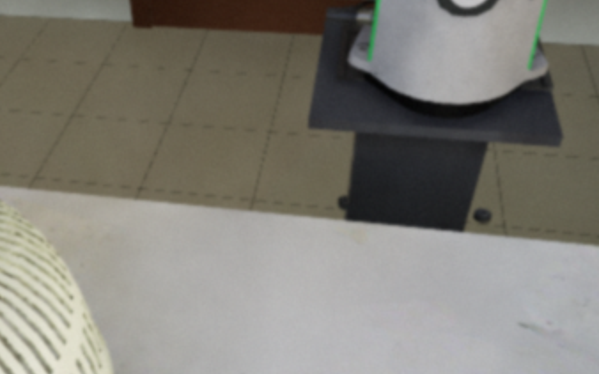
Operator: Along the viewing direction, how far away is the spot at (337, 110) (inches)? Round it.
Robot: approx. 29 inches
Operator: Report the depth value at the spot at (399, 20). In inches, please. Round it.
Robot: approx. 27 inches
Operator: How far is the spot at (365, 128) from me, looking through this camera (inches)? Round it.
Robot: approx. 28 inches
